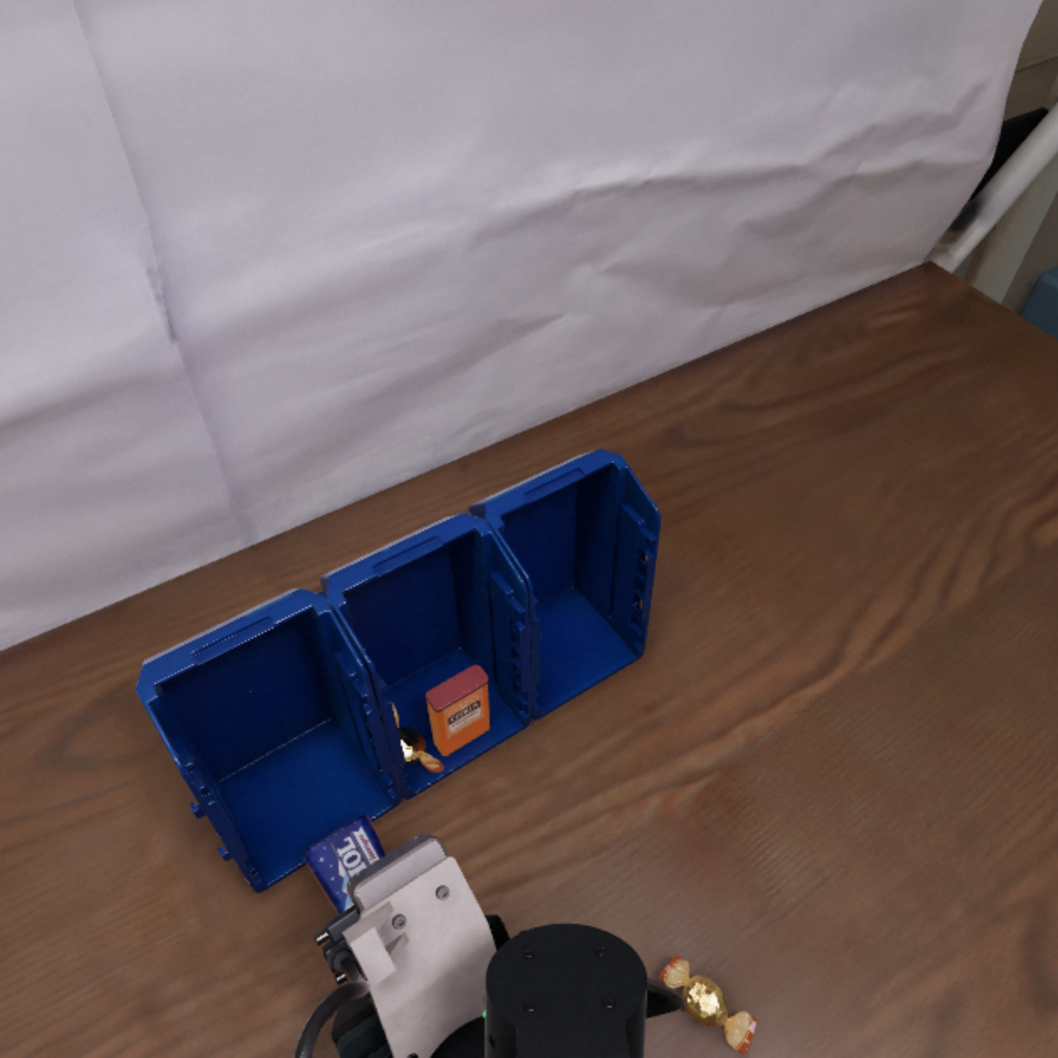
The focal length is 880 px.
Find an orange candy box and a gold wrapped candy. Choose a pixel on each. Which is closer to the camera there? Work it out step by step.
Orange candy box: at (453, 703), depth ≈ 54.0 cm
Gold wrapped candy: at (741, 1025), depth ≈ 48.4 cm
Depths: 48.4 < 54.0
Closer to the camera: gold wrapped candy
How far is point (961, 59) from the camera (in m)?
0.786
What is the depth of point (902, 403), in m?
0.860
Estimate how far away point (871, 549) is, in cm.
73.3
